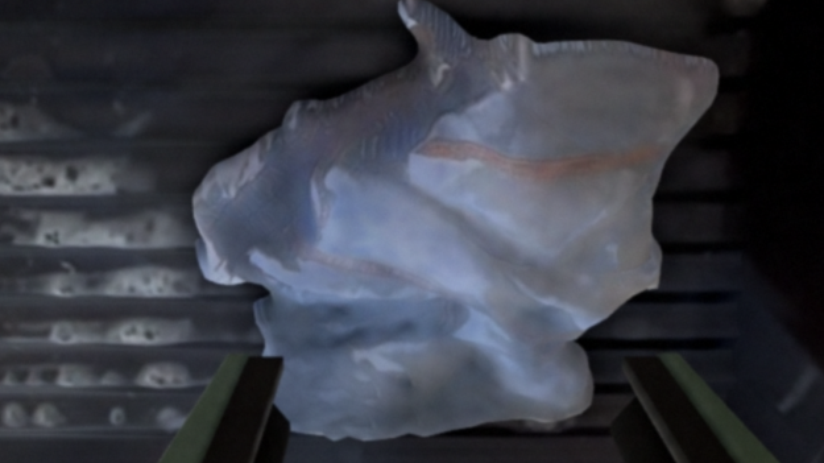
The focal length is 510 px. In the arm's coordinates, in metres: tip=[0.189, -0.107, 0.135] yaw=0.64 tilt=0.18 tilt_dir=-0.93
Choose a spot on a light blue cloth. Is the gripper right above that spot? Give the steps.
Light blue cloth: at (427, 277)
Where the gripper would land: (436, 241)
Gap right in the picture ≈ -0.003 m
Gap up in the picture ≈ -0.012 m
Picture right, in the arm's axes = (cos(yaw), sin(yaw)) = (cos(0.64), sin(0.64)) = (0.802, 0.597)
Picture up, in the arm's axes = (-sin(yaw), cos(yaw)) = (-0.597, 0.802)
Move = gap right × picture right + gap up × picture up = -0.003 × (0.802, 0.597) + (-0.012) × (-0.597, 0.802) = (0.005, -0.011) m
New position = tip + move = (0.189, -0.107) + (0.005, -0.011) = (0.194, -0.118) m
Distance to move = √(0.005² + (-0.011)²) = 0.012 m
Lined up (within 0.02 m)? 0.012 < 0.02, so yes
